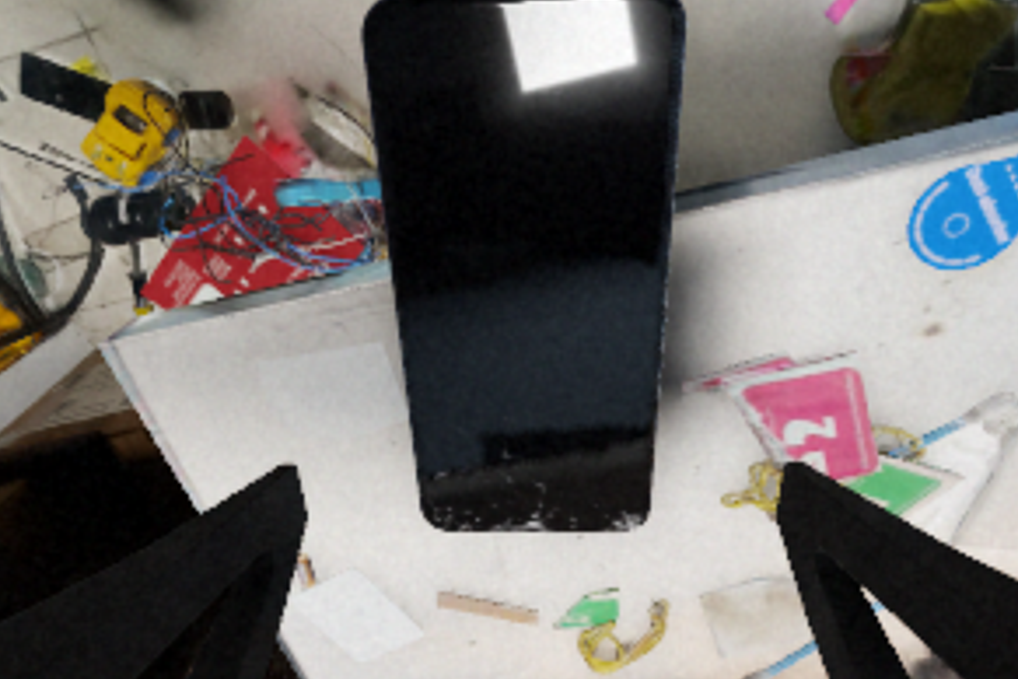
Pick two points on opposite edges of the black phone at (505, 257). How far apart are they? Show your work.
Physical span ≈ 7.4 cm
Edges: (389, 257), (668, 257)
Span in the image = 668 - 389 = 279 px
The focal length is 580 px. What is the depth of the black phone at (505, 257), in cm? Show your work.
Distance from the camera = focal length × physical span / span in the image = 580 × 7.4 / 279 = 15.4 cm
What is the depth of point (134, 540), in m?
0.860
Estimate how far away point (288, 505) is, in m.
0.105
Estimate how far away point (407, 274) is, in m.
0.160
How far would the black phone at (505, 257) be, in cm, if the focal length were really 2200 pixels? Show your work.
Distance from the camera = focal length × physical span / span in the image = 2200 × 7.4 / 279 = 58.4 cm
